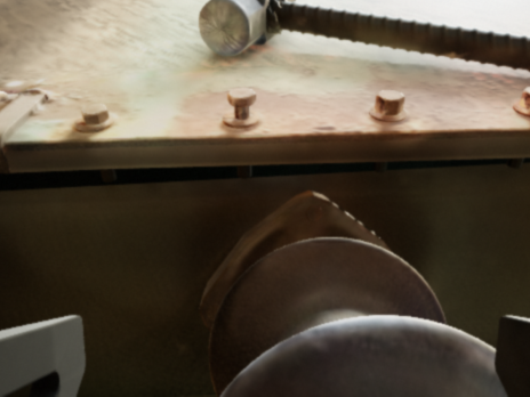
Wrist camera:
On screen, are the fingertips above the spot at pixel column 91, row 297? No.
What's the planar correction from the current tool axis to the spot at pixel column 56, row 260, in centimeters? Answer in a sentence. Aligning the claw with the spot at pixel column 56, row 260 in the gripper's frame takes 16 cm left and 7 cm down.
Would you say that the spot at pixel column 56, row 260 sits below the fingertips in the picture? No.
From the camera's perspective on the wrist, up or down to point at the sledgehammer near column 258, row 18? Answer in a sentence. For the jaws to point directly at the sledgehammer near column 258, row 18, the camera frame direction is up.
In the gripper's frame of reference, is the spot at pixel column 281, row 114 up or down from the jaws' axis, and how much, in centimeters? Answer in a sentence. In the tool frame, the spot at pixel column 281, row 114's up/down displacement from the approach line is 4 cm up.
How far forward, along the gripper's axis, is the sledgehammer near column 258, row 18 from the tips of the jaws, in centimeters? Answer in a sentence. In the gripper's forward direction, the gap from the tips to the sledgehammer near column 258, row 18 measures 30 cm.
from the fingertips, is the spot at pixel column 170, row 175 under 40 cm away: yes
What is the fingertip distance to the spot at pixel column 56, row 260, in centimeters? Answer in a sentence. The separation between the fingertips and the spot at pixel column 56, row 260 measures 29 cm.
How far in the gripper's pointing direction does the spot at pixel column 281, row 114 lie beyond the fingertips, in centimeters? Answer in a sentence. The approach depth from the fingertips to the spot at pixel column 281, row 114 is about 20 cm.
